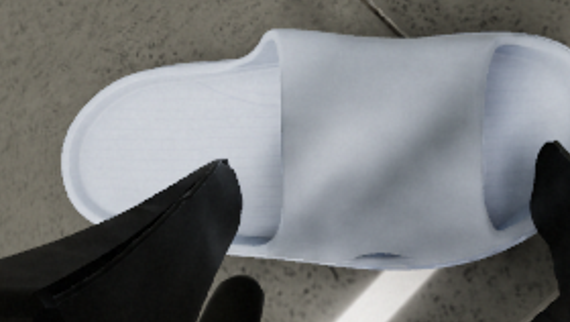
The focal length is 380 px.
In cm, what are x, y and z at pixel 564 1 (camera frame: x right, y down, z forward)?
(12.5, -7.2, 14.3)

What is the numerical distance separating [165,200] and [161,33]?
0.493 ft

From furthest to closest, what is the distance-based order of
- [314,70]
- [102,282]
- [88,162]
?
[88,162], [314,70], [102,282]

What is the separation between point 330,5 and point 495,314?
163mm

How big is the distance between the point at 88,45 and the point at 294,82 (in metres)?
0.16

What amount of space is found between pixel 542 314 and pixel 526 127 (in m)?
0.68

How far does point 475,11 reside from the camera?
0.515 feet

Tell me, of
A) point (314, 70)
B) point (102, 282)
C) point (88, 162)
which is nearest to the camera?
point (102, 282)

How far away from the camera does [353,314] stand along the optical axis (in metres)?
0.17

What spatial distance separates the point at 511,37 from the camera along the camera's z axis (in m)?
0.13

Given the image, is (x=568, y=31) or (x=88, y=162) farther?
(x=88, y=162)

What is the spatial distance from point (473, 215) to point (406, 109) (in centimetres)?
4.6

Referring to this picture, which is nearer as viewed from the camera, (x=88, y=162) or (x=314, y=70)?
(x=314, y=70)

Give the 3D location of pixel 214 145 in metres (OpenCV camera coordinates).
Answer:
(-0.030, -0.008, 0.185)

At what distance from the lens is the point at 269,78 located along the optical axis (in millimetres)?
172

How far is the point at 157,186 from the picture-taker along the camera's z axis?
19.4cm

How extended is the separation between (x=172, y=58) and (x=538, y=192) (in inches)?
7.34

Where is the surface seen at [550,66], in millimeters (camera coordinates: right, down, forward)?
(102, -36, 125)

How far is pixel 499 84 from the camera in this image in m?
0.14

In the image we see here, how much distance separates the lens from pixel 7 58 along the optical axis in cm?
25.3

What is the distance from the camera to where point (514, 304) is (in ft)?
0.49

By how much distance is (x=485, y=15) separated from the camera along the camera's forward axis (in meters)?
0.15
